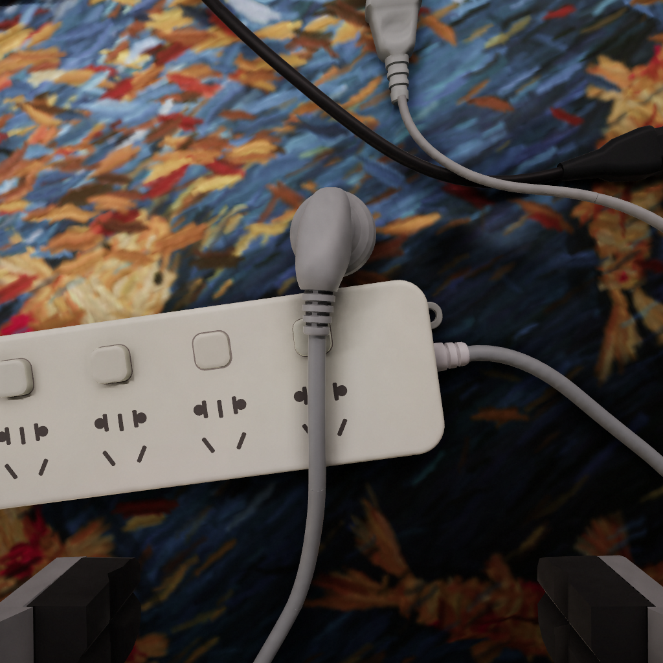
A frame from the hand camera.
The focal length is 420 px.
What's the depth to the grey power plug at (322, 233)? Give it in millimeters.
153mm
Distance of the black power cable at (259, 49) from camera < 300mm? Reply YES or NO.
YES
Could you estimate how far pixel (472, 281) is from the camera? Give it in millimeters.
198mm
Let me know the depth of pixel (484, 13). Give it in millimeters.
198mm
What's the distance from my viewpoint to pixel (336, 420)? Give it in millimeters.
172mm
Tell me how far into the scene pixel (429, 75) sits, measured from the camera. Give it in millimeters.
198mm
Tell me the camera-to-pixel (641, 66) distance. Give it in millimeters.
196mm
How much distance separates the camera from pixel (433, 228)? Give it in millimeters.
192mm
